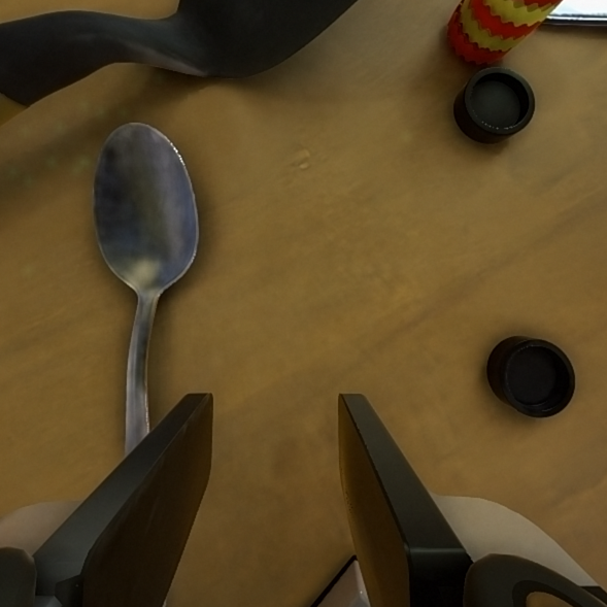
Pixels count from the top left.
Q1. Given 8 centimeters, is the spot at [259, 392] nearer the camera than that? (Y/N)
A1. N

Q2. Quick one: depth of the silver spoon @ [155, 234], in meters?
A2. 0.088

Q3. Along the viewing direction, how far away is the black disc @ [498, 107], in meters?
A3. 0.095

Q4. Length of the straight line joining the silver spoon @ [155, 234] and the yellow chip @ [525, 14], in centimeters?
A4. 17.1

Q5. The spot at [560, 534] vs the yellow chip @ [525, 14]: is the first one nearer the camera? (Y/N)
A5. N

